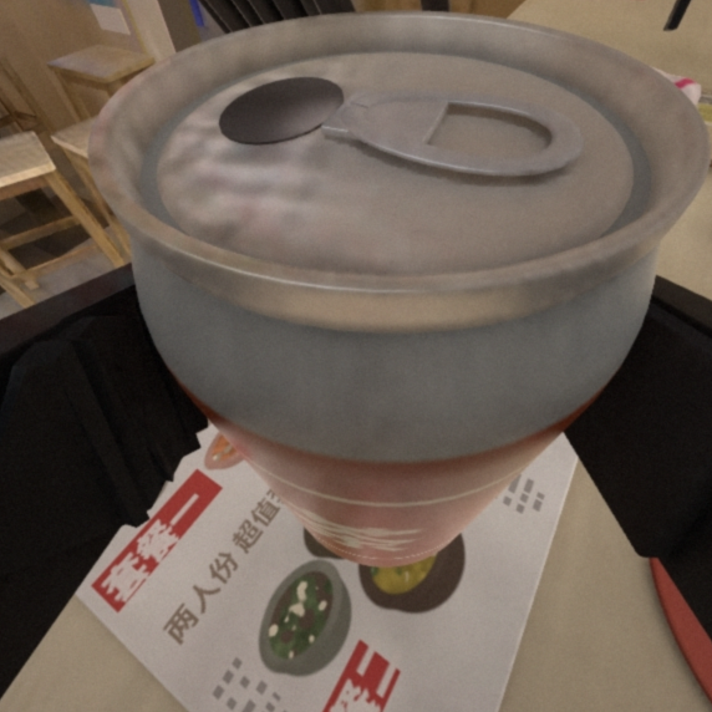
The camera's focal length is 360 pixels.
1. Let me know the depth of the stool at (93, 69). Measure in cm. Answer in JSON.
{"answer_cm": 142.5}
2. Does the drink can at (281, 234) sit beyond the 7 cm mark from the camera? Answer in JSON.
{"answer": false}
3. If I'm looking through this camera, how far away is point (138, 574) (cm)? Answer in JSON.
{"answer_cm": 17.6}
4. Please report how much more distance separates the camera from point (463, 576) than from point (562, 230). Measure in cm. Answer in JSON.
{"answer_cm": 14.0}
